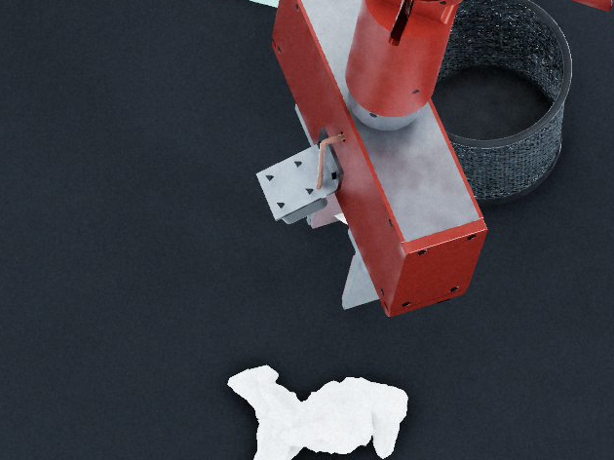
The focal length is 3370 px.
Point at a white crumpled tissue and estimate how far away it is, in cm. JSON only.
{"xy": [340, 429], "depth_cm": 178.5}
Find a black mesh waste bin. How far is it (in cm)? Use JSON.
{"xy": [513, 127], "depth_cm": 186.1}
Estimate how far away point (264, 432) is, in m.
1.790
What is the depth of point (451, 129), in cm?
186.2
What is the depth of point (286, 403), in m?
1.799
